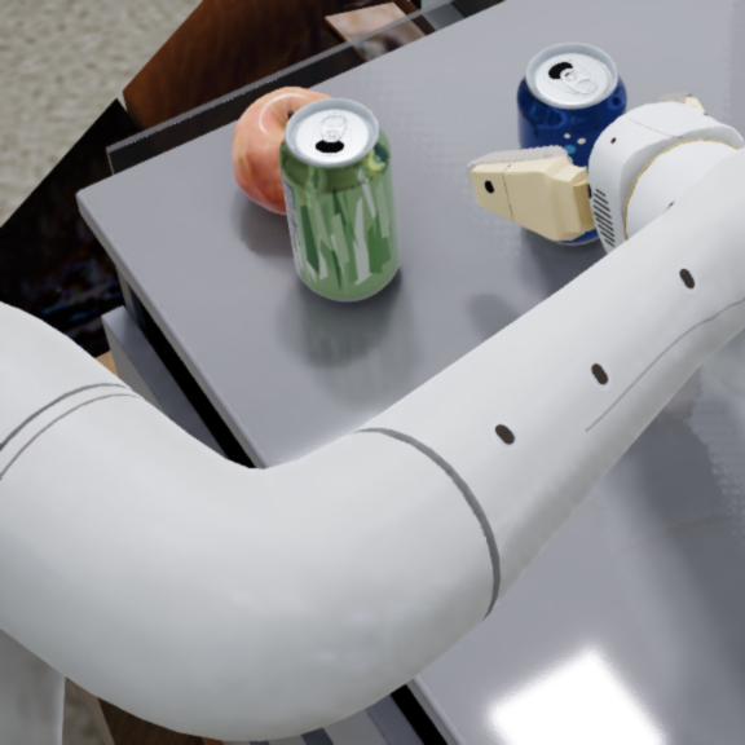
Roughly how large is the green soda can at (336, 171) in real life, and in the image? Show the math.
Real size ≈ 12.7 cm
Endpoints: (326, 98), (355, 301)
Size in pixels = √((355 - 326)² + (301 - 98)²) = 205 px
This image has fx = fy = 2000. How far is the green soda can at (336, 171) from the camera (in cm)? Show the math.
Distance from the camera = focal length · real size / size in pixels = 2000 · 12.7 / 205 = 123.9 cm
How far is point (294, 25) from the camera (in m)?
1.99
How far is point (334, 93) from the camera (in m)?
1.35
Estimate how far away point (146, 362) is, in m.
1.36
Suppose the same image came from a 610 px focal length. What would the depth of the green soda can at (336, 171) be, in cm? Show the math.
Distance from the camera = focal length · real size / size in pixels = 610 · 12.7 / 205 = 37.8 cm
